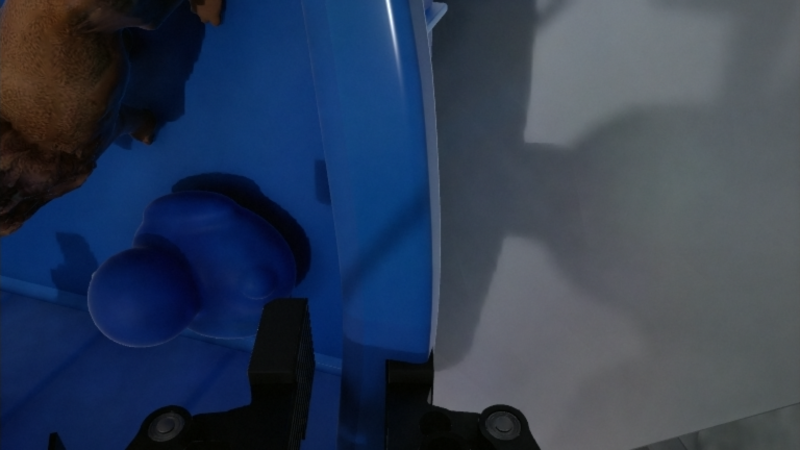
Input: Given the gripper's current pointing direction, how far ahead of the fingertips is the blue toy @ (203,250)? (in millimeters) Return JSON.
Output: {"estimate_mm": 49}
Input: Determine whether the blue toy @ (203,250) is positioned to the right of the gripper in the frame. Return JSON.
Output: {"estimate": false}
